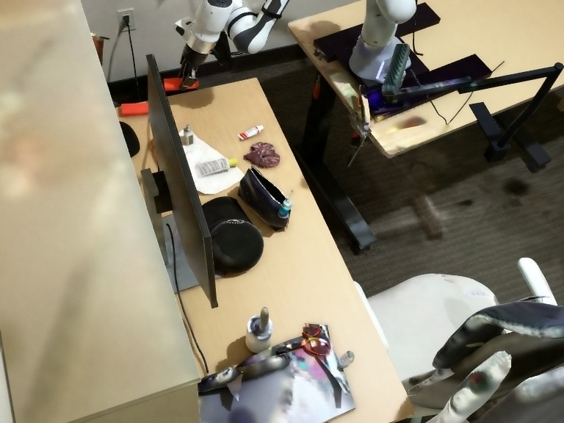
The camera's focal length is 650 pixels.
Input: From the camera's point of view, is the purple scrunchie at 255,154 more than 4 feet away?
Options: No | Yes
Output: Yes
Input: How far away from the viewer does the dark blue pouch at 266,202 sit?
Options: 6 feet | 3 feet | 12 feet
Output: 6 feet
Input: Is the white tube at 220,166 located more distant from the camera compared to the white lint roller at 255,342?
Options: No | Yes
Output: Yes
Input: When you look at this photo, can you tell me which of the two, the surface at 559,253 or the surface at 259,67, is positioned farther away from the camera that took it?
Options: the surface at 259,67 | the surface at 559,253
Output: the surface at 259,67
